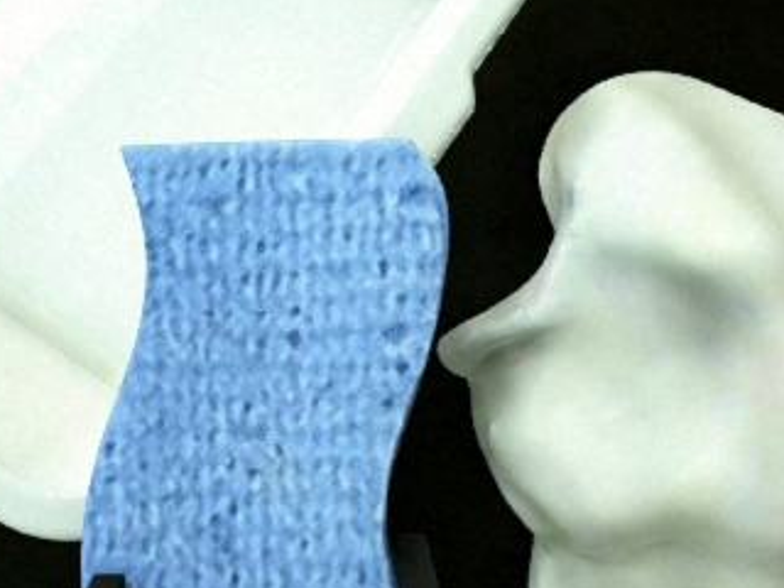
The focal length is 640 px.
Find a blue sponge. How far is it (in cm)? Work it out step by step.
Pixel: (253, 388)
Opposite edges: (115, 399), (404, 428)
Size in the image = sqrt((404 - 115)**2 + (428 - 399)**2) = 290 px
True size ~ 5.9 cm
Distance from the camera = focal length * true size / size in the image = 640 * 5.9 / 290 = 13.0 cm
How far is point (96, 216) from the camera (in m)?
0.270
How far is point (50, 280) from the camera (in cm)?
26.8
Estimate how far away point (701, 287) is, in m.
0.193
